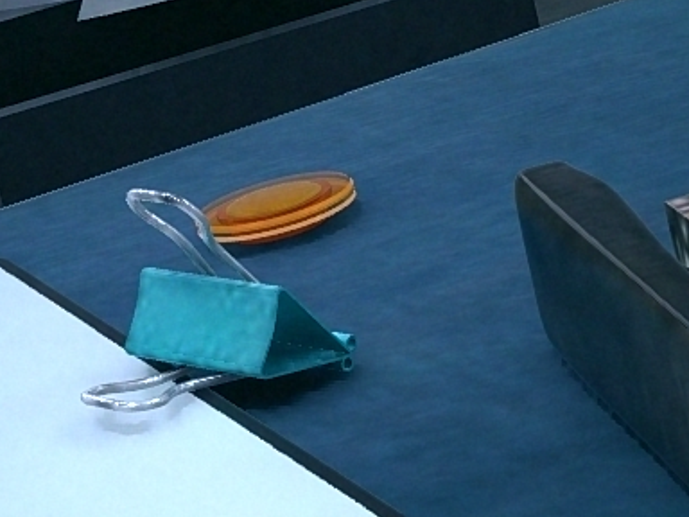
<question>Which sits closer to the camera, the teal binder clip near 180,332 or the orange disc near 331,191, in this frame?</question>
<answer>the teal binder clip</answer>
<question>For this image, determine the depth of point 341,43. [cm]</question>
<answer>about 79.0 centimeters</answer>
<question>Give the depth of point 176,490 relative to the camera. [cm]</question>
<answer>about 45.7 centimeters</answer>
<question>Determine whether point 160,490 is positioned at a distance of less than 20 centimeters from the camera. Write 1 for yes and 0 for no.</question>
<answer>0</answer>
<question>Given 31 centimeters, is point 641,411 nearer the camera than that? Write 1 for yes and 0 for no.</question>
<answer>0</answer>
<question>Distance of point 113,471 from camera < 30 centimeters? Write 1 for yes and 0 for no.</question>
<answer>0</answer>
